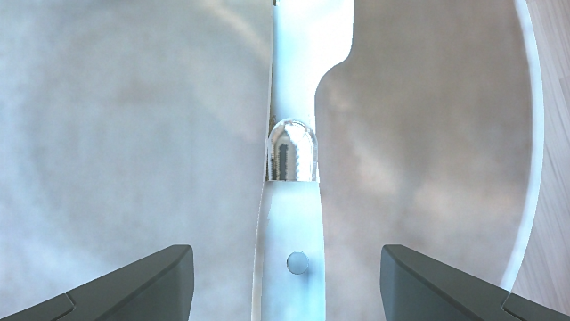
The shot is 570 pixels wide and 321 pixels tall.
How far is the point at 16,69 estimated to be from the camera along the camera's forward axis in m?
0.17

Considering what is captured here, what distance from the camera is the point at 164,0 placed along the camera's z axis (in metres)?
0.19

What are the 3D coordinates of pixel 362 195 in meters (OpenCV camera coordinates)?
(0.029, 0.013, 0.193)

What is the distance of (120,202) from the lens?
0.18 meters

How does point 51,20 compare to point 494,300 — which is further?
point 51,20

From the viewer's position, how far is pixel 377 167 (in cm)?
19.2

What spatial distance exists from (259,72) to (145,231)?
0.244 feet

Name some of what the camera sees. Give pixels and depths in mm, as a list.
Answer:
- knife [283, 214]: 113 mm

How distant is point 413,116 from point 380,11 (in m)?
0.04

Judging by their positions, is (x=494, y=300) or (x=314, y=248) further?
(x=314, y=248)

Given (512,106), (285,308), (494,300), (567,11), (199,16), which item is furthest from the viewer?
(567,11)

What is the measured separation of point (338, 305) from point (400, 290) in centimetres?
8.6

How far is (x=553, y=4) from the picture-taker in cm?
26.6

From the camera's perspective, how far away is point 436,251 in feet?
0.54

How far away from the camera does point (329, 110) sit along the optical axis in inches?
8.01

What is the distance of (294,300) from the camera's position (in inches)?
4.40

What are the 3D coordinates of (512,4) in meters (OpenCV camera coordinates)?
(0.065, -0.045, 0.148)

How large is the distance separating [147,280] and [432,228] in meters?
0.11
